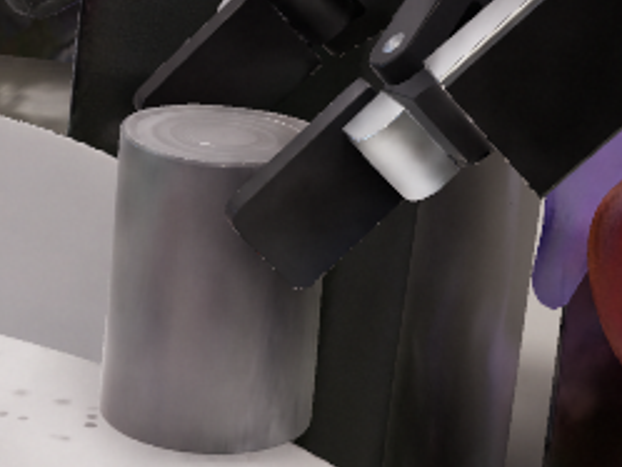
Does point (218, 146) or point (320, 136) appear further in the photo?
point (218, 146)

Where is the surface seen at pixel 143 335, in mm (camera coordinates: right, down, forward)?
(-33, 20, 442)

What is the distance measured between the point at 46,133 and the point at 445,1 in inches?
22.56

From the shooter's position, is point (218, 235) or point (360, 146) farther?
point (218, 235)

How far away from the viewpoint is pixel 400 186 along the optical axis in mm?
407

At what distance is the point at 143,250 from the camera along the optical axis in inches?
17.25

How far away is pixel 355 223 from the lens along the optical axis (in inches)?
16.41

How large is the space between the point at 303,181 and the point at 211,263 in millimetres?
32

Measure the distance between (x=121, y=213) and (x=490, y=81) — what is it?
9.2 cm

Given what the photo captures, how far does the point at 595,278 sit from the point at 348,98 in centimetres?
67.2

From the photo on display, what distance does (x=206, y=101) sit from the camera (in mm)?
478

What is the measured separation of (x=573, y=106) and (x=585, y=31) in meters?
0.014

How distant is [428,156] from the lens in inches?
15.86

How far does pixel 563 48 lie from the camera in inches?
15.24

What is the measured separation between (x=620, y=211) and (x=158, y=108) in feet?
2.075

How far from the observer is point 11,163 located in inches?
35.72

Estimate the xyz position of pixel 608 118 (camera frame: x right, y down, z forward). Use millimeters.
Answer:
(53, -20, 394)

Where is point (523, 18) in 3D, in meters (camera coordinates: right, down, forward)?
(0.036, -0.037, 0.383)

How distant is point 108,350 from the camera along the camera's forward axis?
45.3 centimetres

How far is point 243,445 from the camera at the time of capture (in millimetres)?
446
